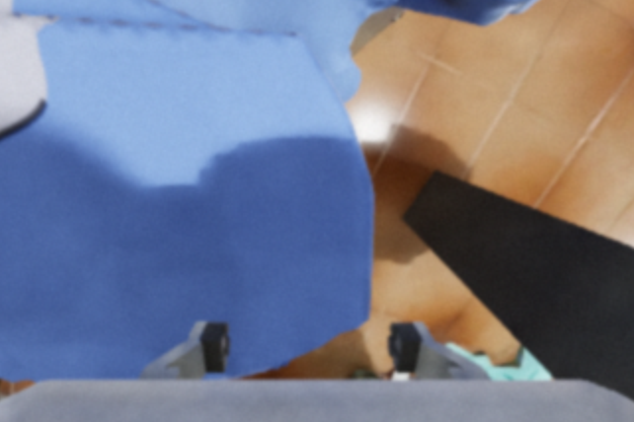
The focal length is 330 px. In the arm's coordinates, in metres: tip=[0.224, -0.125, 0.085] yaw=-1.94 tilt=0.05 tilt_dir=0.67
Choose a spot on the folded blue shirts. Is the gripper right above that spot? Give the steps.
Folded blue shirts: at (70, 174)
Spot straight below the gripper: (307, 249)
Offset right in the image ≈ -0.177 m
Offset up in the image ≈ 0.059 m
Image right, in the arm's axes = (cos(yaw), sin(yaw)) = (cos(-1.94), sin(-1.94)) = (-0.361, -0.933)
Image up, in the arm's axes = (-sin(yaw), cos(yaw)) = (0.933, -0.361)
Move = offset right × image right + offset up × image up = -0.177 × (-0.361, -0.933) + 0.059 × (0.933, -0.361) = (0.119, 0.144) m
Target = tip + move = (0.224, -0.125) + (0.119, 0.144) = (0.343, 0.019) m
Length of the move = √(0.119² + 0.144²) = 0.187 m
Lined up (within 0.02 m)? 0.187 ≥ 0.02, so no
